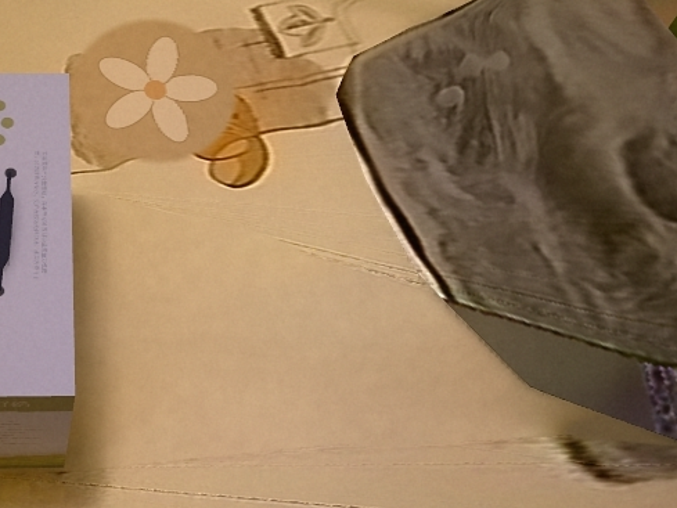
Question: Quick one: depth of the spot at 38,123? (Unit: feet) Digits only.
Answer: 3.8

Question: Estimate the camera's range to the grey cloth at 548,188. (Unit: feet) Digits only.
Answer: 4.7

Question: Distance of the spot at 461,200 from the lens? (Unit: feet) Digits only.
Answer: 4.7

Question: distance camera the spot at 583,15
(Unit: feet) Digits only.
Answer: 4.8

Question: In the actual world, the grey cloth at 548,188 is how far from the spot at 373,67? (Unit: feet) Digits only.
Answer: 0.7

